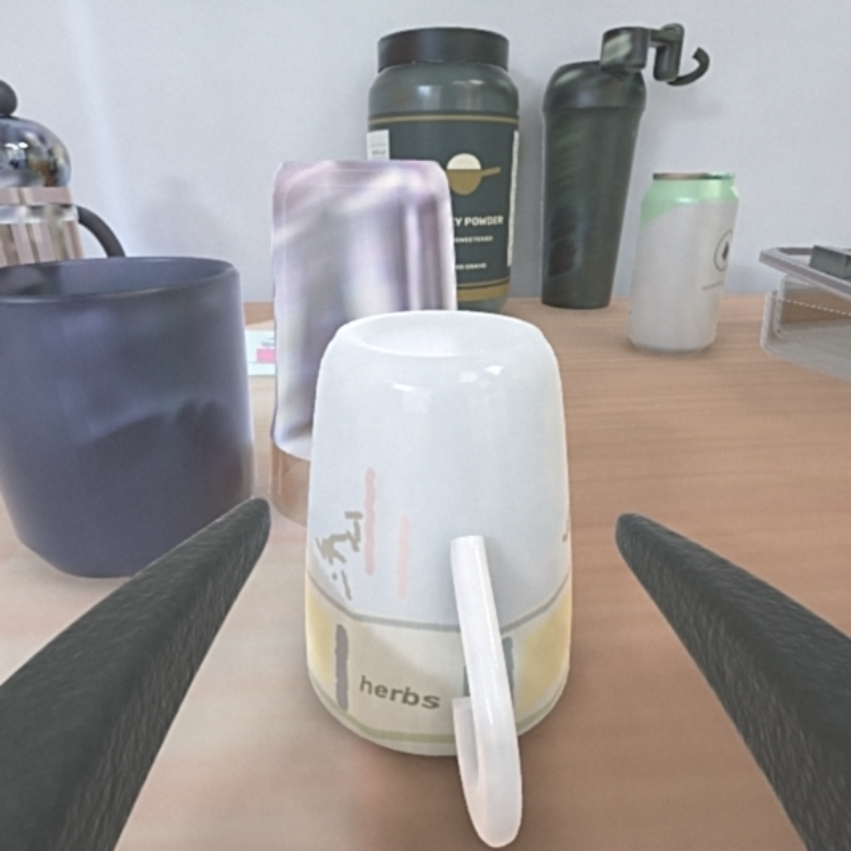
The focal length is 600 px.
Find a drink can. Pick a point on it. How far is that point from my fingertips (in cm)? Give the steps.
Where the fingertips would meet: pixel (443, 515), depth ≈ 14.7 cm
Drink can: pixel (678, 307), depth ≈ 41.5 cm
Forward = object depth - fingertip depth = 41.5 - 14.7 = 26.8 cm
Right of the fingertips ≈ 17.2 cm
Down from the fingertips ≈ -10.4 cm
Total distance = √(forward² + right² + down²) = √(26.8² + 17.2² + (-10.4)²) = 33.5 cm
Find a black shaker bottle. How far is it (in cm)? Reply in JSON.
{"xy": [589, 156], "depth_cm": 52.3}
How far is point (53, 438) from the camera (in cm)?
16.6
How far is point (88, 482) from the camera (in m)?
0.172
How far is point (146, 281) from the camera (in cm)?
23.0
